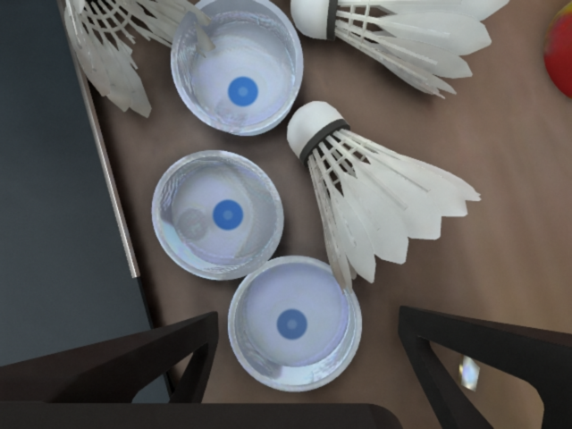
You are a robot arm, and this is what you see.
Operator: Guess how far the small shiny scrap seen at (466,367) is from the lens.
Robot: Roughly 12.9 cm
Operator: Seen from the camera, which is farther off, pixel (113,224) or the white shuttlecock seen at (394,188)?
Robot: Pixel (113,224)
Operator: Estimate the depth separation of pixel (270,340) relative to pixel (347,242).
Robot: Roughly 3.4 cm
